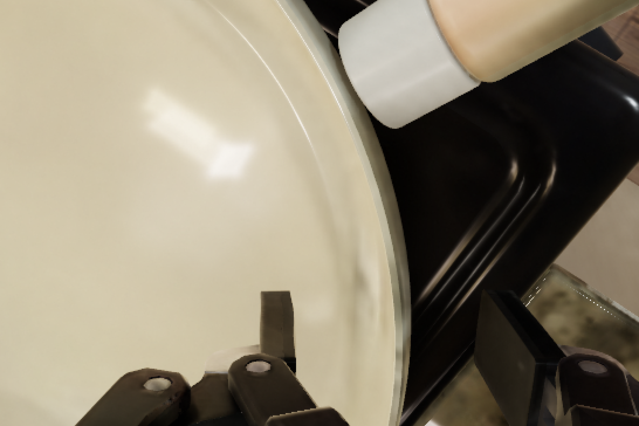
The surface at (583,124), relative to the gripper: left side or right side? right
How much further along its pointing direction must the tool tip go to reach the level of the surface at (583,124)? Round it. 3 cm
Do I correct left or right to get aligned with the surface at (221,53)? left
Please tell me how far I should go up or down in the tool frame to center on the surface at (321,397). Round it. down: 5 cm
Could you tell me how far to the left or right the surface at (321,397) is from the fingers? Round it. left: 1 cm
Estimate the distance from the camera to the surface at (221,53). Round it. 21 cm
